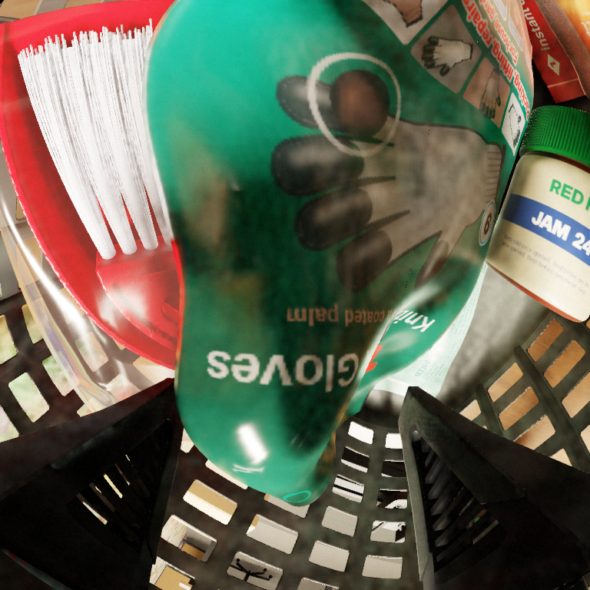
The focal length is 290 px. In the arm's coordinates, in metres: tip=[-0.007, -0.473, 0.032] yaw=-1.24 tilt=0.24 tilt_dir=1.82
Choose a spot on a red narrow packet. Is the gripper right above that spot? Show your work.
Red narrow packet: at (560, 92)
Spot straight below the gripper: (319, 343)
Error right in the picture ≈ 0.128 m
Error up in the picture ≈ 0.143 m
Picture right, in the arm's axes = (cos(yaw), sin(yaw)) = (cos(-1.24), sin(-1.24)) = (0.325, -0.946)
Picture up, in the arm's axes = (-sin(yaw), cos(yaw)) = (0.946, 0.325)
Move = error right × picture right + error up × picture up = 0.128 × (0.325, -0.946) + 0.143 × (0.946, 0.325) = (0.177, -0.075) m
Target = tip + move = (-0.007, -0.473) + (0.177, -0.075) = (0.170, -0.548) m
Distance to move = √(0.177² + (-0.075)²) = 0.192 m
Lined up (within 0.02 m)? 0.192 ≥ 0.02, so no
